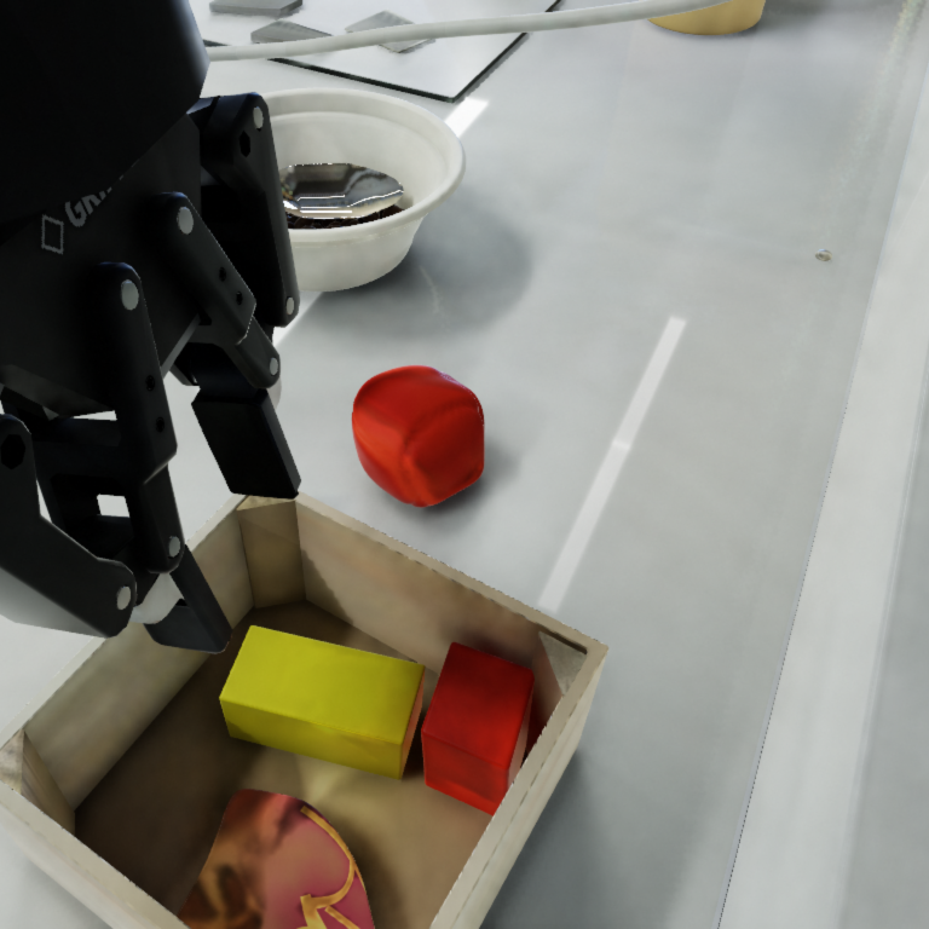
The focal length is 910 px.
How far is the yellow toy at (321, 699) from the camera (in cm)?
29.4
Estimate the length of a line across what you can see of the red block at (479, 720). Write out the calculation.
Actual size ≈ 4.9 cm
Edge pixels: (453, 798), (501, 658)
Size in pixels = √((501 - 453)² + (798 - 658)²) = 148 px
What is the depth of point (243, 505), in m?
0.310
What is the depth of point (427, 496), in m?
0.373
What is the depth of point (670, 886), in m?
0.283
